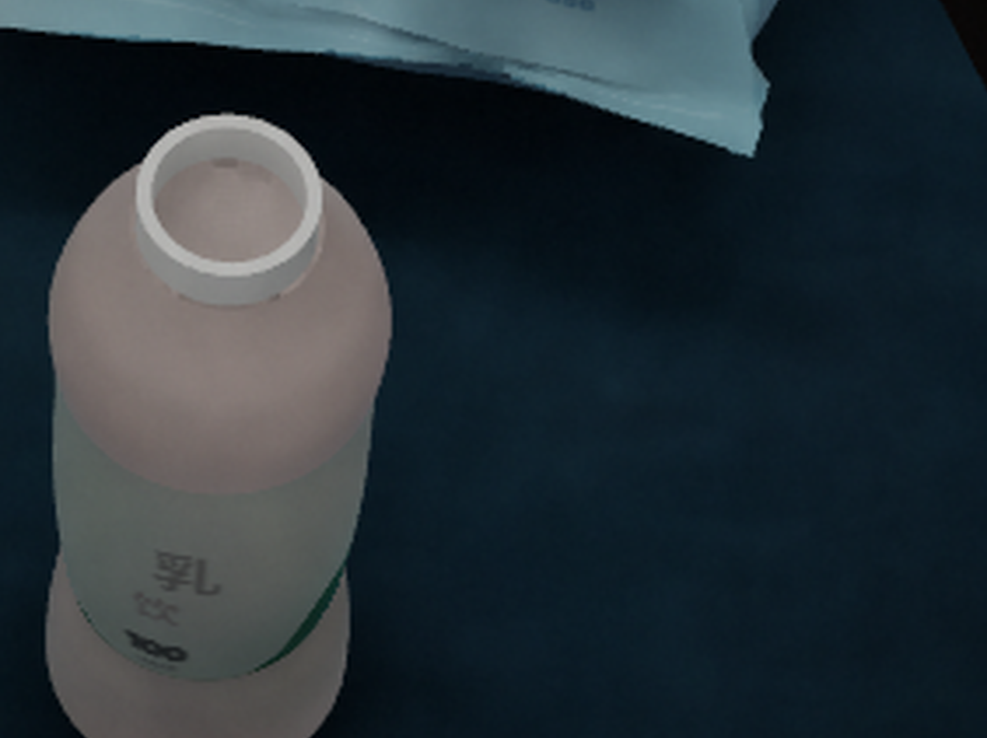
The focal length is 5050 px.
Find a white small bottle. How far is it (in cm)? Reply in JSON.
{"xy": [187, 400], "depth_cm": 52.6}
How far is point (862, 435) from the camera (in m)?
0.648
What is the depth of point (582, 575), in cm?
63.5
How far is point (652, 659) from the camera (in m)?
0.631
